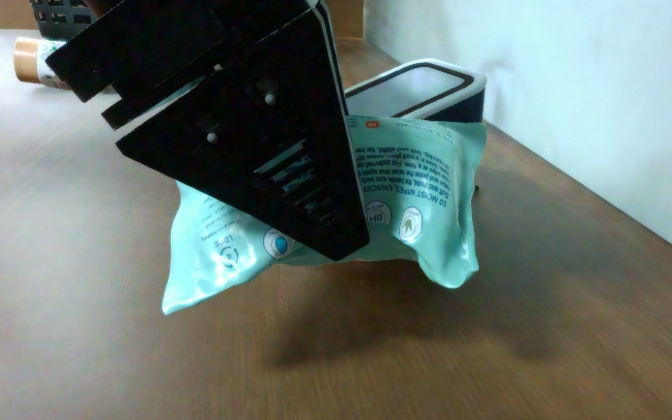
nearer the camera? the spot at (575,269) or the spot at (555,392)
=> The spot at (555,392).
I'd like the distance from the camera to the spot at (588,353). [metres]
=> 0.25 m.
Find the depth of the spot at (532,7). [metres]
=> 0.54 m.
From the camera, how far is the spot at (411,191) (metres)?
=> 0.21 m.
